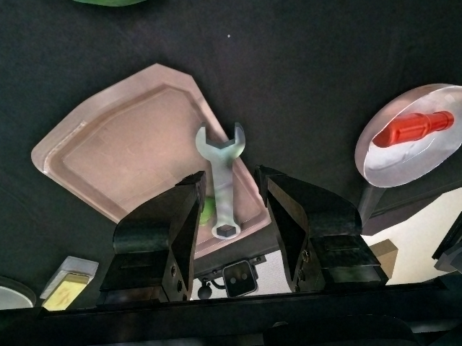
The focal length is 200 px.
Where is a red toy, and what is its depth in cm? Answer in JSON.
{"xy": [419, 130], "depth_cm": 19.7}
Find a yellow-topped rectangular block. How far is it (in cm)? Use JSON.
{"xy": [55, 303], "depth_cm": 25.3}
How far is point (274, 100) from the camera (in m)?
0.187
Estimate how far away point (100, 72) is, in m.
0.150
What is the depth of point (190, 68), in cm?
15.9
